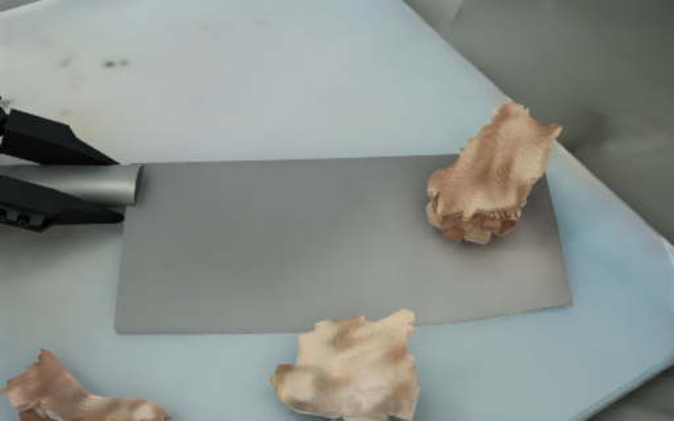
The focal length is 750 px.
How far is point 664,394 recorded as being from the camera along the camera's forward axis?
0.32 meters

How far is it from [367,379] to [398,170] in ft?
0.41

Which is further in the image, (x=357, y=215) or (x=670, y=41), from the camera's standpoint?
(x=670, y=41)

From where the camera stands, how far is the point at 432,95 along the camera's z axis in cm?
42.9

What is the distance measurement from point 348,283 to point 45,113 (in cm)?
20.8

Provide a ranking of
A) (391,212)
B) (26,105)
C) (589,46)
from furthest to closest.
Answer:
(589,46)
(26,105)
(391,212)

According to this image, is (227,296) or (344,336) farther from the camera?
(227,296)

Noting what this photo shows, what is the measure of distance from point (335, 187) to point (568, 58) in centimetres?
19.8

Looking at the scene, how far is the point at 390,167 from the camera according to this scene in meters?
0.37

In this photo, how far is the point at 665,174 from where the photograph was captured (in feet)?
1.31

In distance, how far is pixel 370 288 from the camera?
1.097 ft

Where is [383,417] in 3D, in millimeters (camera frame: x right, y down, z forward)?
(17, 76, 276)

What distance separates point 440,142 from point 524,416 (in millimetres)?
159

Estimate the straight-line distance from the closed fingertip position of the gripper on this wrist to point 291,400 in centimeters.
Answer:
6.2

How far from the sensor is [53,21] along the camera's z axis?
1.575ft

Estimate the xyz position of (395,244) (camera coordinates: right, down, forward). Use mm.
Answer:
(27, 15, 346)

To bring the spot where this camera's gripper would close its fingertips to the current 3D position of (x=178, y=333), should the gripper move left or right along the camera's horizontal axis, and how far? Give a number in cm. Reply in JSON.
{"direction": "left", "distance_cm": 7.6}

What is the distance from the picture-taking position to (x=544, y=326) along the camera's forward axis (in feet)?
1.07

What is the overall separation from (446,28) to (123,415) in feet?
1.06

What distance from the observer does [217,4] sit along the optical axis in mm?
491

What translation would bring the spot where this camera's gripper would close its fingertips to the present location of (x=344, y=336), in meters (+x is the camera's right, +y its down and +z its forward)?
(-0.005, -0.016, 0.059)

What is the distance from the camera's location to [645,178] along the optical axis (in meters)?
0.40

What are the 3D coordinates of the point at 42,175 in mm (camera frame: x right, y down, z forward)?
(-139, -16, 356)

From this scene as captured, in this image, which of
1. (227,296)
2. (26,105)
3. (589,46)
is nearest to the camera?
(227,296)

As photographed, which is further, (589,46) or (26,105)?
(589,46)

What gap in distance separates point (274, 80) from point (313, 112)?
3.7cm
